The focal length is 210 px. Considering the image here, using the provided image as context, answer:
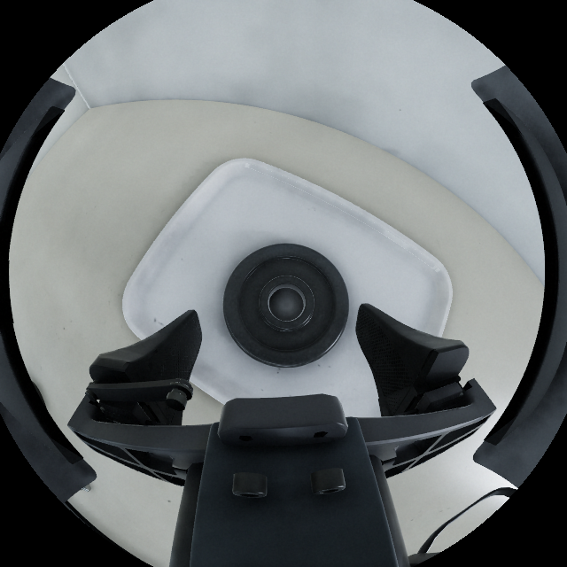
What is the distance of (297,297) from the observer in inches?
6.49

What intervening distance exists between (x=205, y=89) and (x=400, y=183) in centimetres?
32.1

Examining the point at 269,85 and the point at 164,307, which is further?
the point at 269,85

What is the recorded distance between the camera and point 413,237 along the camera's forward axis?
18.7cm

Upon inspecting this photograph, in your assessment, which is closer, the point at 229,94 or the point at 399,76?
the point at 399,76

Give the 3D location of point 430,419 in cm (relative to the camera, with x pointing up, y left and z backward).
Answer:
(-3.8, -4.0, -4.1)

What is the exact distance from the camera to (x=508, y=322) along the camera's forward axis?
166 mm

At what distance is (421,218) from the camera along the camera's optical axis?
0.637 feet

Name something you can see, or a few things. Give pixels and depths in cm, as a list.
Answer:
- black plate [244,297]: 15.2 cm

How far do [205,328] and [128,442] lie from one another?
12.4cm

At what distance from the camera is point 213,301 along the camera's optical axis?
16.2 centimetres

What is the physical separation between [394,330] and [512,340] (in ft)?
0.882

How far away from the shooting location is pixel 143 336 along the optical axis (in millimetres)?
145

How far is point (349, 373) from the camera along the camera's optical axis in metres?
0.151

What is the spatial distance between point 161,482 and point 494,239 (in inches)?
19.56

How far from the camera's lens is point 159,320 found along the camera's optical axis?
15.7 cm

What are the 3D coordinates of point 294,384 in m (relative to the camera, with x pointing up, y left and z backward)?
(-0.075, -0.008, -0.148)

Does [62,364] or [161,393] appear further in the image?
[62,364]
